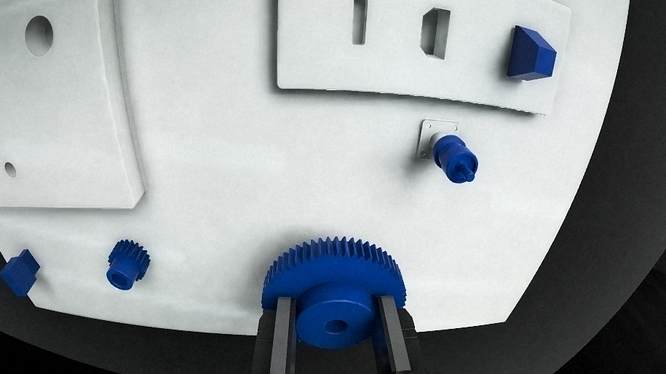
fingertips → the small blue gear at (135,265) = 0.107 m.
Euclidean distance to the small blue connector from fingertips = 0.080 m.
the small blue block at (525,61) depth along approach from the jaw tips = 0.022 m.
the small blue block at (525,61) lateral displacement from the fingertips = 0.066 m to the right.
